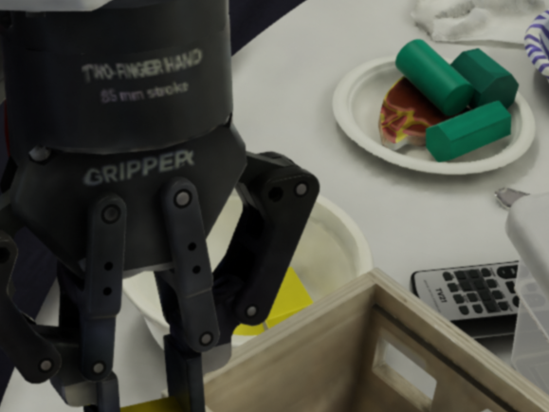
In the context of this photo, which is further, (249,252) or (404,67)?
(404,67)

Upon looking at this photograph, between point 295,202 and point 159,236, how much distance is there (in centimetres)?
5.1

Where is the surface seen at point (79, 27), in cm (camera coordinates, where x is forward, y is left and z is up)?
(41.4, 5.8, 5.3)

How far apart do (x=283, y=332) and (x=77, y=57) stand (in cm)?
26.8

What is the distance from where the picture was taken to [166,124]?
429 millimetres

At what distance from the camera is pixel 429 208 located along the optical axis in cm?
97.1

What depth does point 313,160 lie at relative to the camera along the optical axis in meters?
1.00

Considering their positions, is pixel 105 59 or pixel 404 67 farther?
pixel 404 67

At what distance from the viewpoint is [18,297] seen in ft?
6.38

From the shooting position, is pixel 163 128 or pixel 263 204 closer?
pixel 163 128

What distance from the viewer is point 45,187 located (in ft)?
1.47

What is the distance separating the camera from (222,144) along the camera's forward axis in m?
0.47

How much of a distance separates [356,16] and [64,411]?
49.5 centimetres

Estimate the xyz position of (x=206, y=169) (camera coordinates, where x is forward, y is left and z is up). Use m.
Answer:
(0.471, 0.023, 0.012)

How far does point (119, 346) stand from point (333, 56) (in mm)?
368

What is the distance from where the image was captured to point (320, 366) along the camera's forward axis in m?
0.69

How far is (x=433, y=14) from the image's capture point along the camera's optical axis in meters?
1.15

